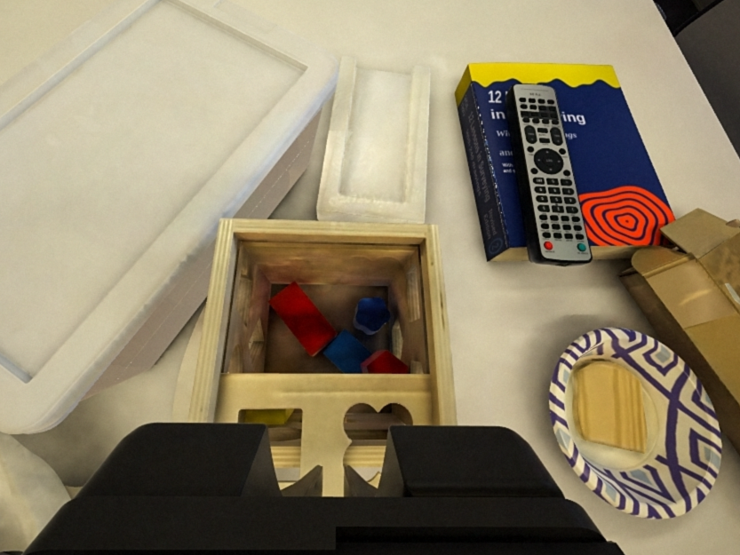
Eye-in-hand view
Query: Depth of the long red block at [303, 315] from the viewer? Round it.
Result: Depth: 27 centimetres.
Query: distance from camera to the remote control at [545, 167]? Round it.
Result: The depth is 31 centimetres.
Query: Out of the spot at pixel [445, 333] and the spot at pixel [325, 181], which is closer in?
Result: It looks like the spot at pixel [445, 333] is nearer.
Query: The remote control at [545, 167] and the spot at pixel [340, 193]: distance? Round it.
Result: It comes to 21 centimetres.
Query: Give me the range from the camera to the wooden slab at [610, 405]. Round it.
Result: Around 32 centimetres.
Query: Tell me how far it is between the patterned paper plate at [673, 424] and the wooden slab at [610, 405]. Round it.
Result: It's about 6 centimetres.
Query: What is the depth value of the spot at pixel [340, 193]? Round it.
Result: Around 34 centimetres.
